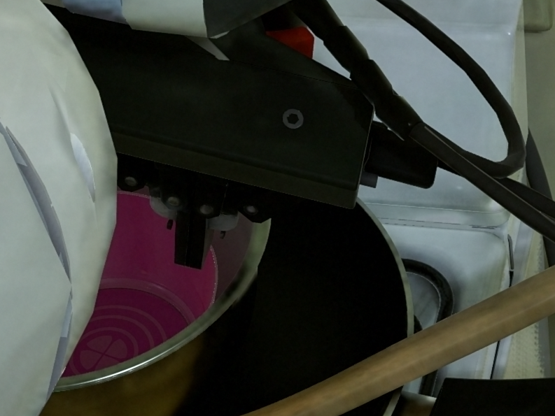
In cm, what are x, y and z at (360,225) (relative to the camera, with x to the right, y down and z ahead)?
(3.8, 0.8, 98.2)

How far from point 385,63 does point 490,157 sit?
6.8cm

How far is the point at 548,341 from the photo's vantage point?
1.190 meters

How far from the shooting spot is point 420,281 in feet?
3.463

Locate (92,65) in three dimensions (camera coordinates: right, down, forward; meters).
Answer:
(-0.062, -0.048, 0.730)

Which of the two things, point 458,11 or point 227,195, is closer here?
point 227,195

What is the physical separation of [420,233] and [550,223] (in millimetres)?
398

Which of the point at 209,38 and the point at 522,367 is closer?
the point at 209,38

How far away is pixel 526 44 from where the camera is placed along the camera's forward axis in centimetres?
109.2

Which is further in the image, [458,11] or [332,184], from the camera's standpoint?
[458,11]

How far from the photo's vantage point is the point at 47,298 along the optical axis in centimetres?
40.1

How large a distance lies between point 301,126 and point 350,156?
0.020m

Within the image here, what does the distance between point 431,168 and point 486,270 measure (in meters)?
0.323

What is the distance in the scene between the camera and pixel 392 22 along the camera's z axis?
3.358 feet

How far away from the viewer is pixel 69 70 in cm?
43.5

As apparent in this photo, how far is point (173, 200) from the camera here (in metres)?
0.876

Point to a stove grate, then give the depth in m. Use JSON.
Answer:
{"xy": [438, 280], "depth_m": 1.039}

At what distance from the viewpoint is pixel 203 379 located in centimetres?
91.5
